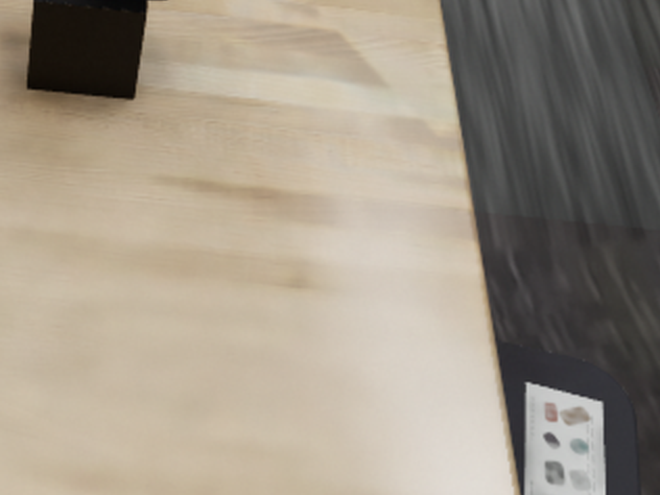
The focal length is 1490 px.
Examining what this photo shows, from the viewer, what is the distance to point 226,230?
83.6 centimetres

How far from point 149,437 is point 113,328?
0.07 meters

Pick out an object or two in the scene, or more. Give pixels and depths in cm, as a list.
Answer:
- black block [82, 49]: 86.6 cm

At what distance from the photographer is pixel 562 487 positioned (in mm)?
1362

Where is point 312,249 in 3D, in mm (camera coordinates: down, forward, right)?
(1, 839, -10)

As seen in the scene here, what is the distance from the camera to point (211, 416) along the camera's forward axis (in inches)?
29.34

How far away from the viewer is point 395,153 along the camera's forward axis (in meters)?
0.91

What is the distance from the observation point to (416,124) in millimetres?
933

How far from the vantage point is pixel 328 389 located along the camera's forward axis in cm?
77.2

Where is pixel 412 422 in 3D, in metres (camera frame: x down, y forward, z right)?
(0.088, 0.768, 0.041)

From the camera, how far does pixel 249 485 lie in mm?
722

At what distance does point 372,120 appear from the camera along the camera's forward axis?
928 millimetres
